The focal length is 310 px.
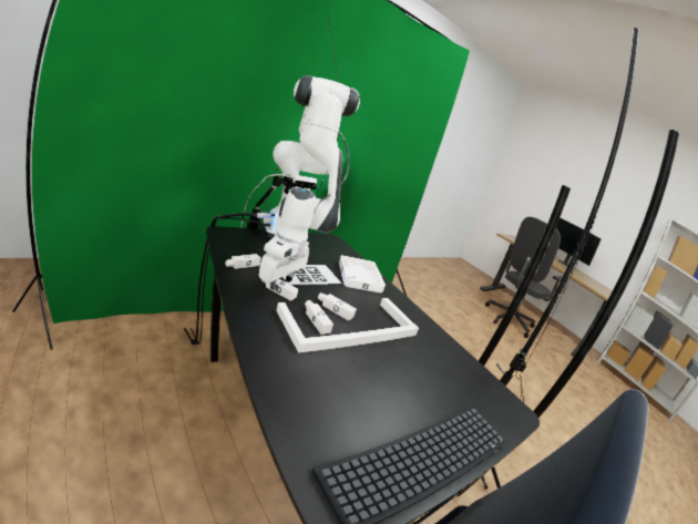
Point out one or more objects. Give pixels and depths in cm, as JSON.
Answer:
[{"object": "keyboard", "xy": [449, 449], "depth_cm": 53.3}, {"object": "stand", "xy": [517, 360], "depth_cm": 95.4}, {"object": "white tabletop", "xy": [355, 269], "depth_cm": 125.5}]

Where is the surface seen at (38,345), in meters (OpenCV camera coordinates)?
(-1.677, 0.451, 1.032)

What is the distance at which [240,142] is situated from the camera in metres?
1.487

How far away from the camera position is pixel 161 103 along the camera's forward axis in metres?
1.171

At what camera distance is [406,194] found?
7.382ft

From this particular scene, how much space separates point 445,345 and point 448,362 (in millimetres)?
92

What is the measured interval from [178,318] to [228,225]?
0.672m

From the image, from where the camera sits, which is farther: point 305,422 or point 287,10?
point 287,10

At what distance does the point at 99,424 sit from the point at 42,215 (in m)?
1.017

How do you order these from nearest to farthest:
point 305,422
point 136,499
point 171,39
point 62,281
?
point 305,422, point 136,499, point 171,39, point 62,281

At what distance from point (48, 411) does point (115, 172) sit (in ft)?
3.893

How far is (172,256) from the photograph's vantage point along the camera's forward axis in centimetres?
156.6

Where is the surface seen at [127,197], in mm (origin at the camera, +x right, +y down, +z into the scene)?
(-1131, -329, 1289)

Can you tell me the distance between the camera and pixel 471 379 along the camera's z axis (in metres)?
0.794

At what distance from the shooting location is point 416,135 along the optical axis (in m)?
2.057

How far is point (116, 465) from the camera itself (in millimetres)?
781

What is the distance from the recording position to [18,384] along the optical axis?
2.570 feet

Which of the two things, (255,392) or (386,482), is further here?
(255,392)
